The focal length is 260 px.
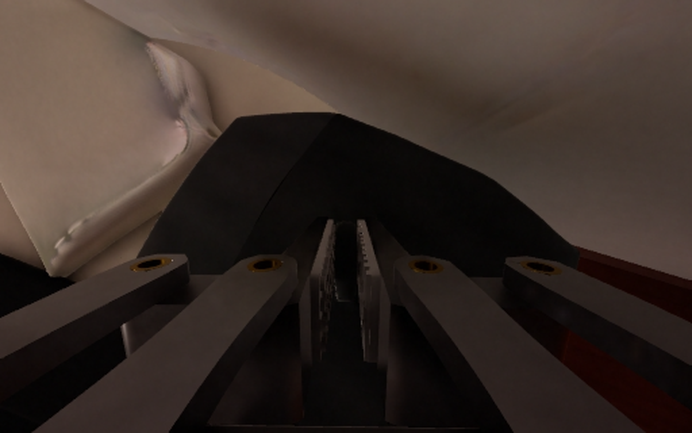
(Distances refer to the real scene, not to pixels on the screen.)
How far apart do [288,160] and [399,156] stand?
5.9 cm

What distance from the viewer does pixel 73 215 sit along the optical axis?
209 millimetres

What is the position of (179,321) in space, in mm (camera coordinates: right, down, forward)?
(-19, 12, 29)

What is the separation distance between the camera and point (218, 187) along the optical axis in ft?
0.48

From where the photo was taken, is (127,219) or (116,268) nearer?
(116,268)

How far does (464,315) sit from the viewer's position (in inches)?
1.21

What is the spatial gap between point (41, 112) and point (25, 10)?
10.3 centimetres

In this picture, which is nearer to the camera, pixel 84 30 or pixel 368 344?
pixel 368 344

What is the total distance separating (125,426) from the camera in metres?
0.02

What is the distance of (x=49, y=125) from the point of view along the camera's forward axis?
218mm

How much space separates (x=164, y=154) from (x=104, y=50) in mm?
116

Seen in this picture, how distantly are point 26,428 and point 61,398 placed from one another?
40mm

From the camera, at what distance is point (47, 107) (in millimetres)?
221

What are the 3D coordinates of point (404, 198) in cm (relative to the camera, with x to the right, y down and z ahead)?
(3.0, -0.9, 13.1)

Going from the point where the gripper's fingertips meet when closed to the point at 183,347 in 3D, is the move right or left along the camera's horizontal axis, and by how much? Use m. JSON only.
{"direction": "left", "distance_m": 0.016}

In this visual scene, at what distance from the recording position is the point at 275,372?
4.3 cm

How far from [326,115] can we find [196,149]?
139 millimetres

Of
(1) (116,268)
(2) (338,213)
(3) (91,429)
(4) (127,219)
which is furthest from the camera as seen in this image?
(4) (127,219)

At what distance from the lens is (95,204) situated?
0.21 meters

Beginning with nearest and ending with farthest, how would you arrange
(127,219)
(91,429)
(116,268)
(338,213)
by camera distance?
(91,429) < (116,268) < (338,213) < (127,219)

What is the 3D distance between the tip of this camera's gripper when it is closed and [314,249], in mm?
40

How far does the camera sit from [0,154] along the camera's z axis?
0.724 ft

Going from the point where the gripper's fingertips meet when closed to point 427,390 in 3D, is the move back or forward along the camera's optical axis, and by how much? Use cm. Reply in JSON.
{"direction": "back", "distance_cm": 6.2}

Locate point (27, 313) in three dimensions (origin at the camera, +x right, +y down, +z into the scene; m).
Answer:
(-0.038, 0.012, 0.031)

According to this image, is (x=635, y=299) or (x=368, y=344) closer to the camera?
(x=635, y=299)

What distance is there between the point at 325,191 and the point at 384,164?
0.119 ft

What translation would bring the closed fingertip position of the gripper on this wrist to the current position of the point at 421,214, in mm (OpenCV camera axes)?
(38, -13, 25)
